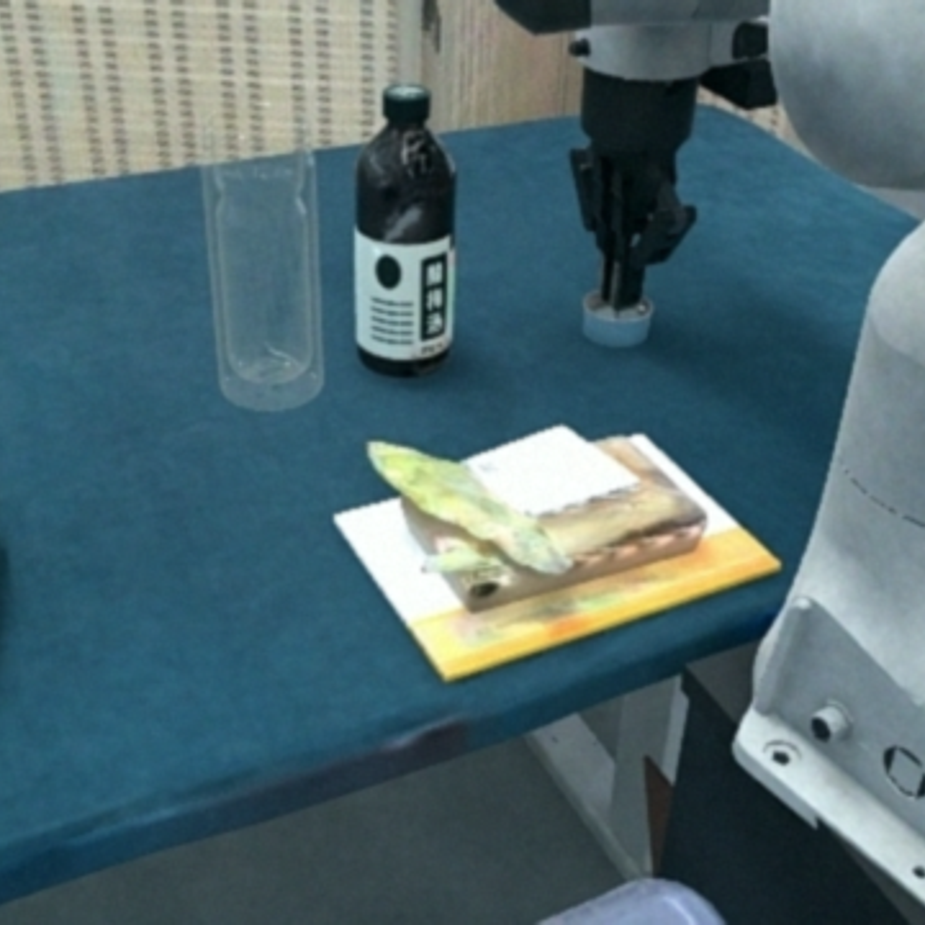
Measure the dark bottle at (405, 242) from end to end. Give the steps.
Physical span ~ 16.8 cm
Endpoints: (405, 123), (405, 377)
Apparent span = 377 - 123 = 254 px
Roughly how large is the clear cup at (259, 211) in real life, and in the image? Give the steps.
Physical span ~ 19.0 cm
Endpoints: (255, 103), (269, 410)
Apparent span = sqrt((269 - 255)**2 + (410 - 103)**2) = 307 px
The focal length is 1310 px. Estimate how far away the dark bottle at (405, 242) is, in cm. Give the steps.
Distance = focal length * physical span / apparent span = 1310 * 16.8 / 254 = 86.6 cm
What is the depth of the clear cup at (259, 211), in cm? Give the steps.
Distance = focal length * physical span / apparent span = 1310 * 19.0 / 307 = 81.1 cm
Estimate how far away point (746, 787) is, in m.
0.645
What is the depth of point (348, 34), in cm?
124.1
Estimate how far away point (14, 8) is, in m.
1.215
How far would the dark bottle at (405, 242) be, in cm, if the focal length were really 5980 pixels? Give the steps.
Distance = focal length * physical span / apparent span = 5980 * 16.8 / 254 = 395.5 cm
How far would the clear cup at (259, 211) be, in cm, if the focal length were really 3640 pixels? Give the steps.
Distance = focal length * physical span / apparent span = 3640 * 19.0 / 307 = 225.3 cm
